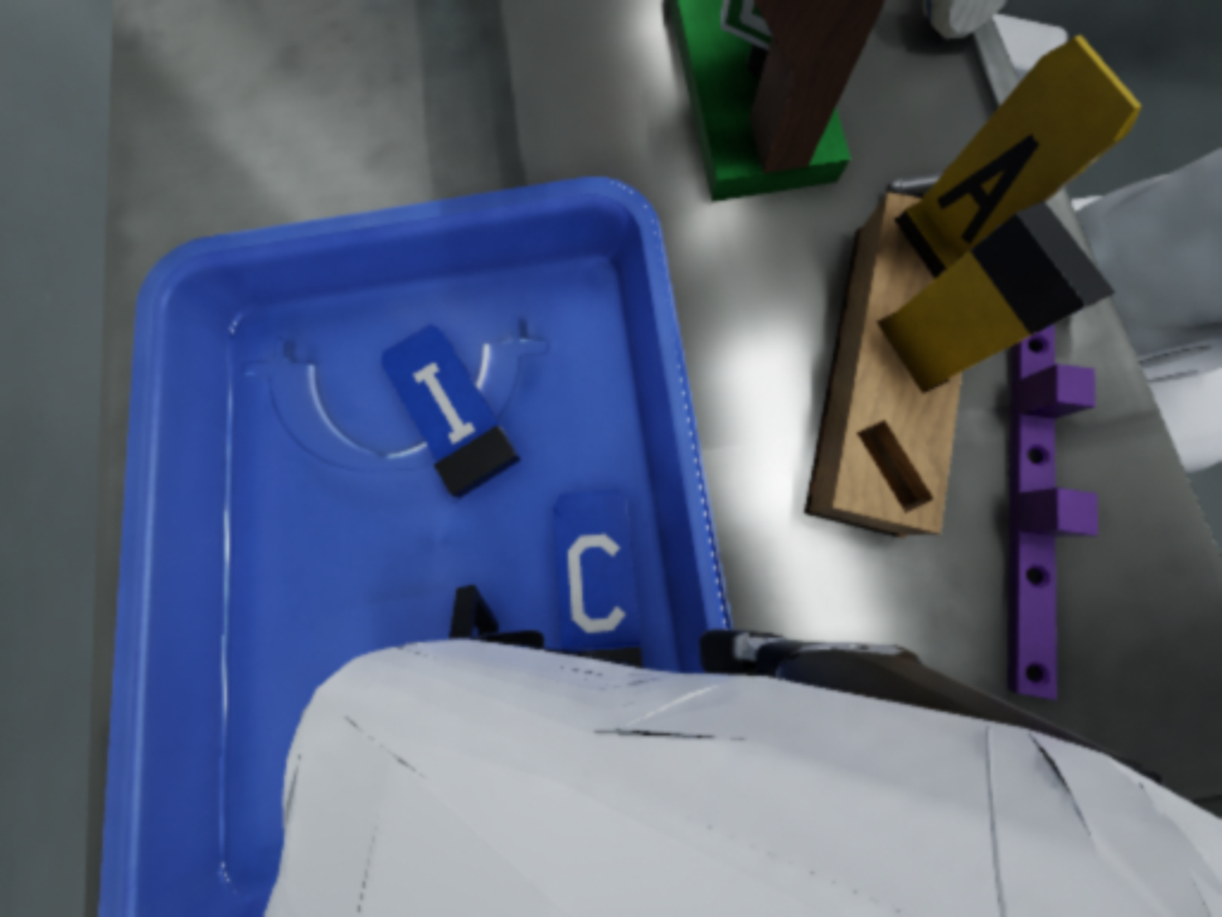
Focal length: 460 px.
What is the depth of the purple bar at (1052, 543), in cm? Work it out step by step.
Actual span ≈ 14.6 cm
Endpoints: (1050, 699), (1055, 363)
Span in pixels = sqrt((1055 - 1050)^2 + (699 - 363)^2) = 336 px
Distance = focal length * actual span / span in pixels = 460 * 14.6 / 336 = 20.0 cm
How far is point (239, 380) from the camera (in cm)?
24.5
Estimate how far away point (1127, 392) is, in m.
0.23
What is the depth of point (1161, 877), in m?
0.02
